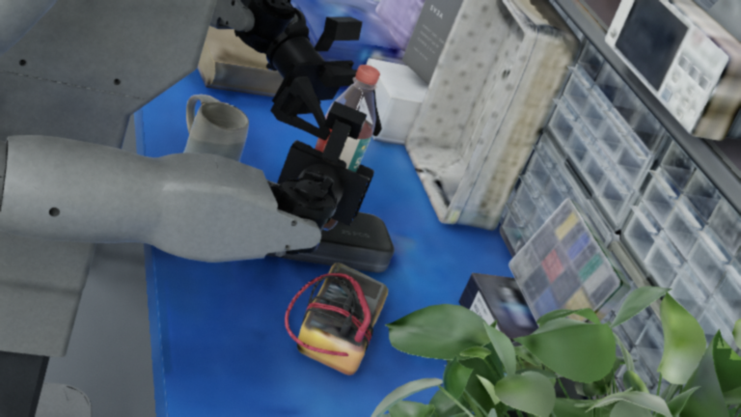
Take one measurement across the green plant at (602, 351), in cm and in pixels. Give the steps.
Actual size ≈ 31.9 cm
Endpoints: (400, 351), (734, 351)
Size in pixels = 734 − 400 = 334 px
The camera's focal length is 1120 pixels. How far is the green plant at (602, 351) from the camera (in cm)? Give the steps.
Depth = focal length × actual size ÷ size in pixels = 1120 × 31.9 ÷ 334 = 107.0 cm
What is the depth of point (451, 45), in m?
1.84
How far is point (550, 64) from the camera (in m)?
1.62
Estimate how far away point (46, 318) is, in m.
1.46
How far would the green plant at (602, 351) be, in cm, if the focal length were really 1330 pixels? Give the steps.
Depth = focal length × actual size ÷ size in pixels = 1330 × 31.9 ÷ 334 = 127.0 cm
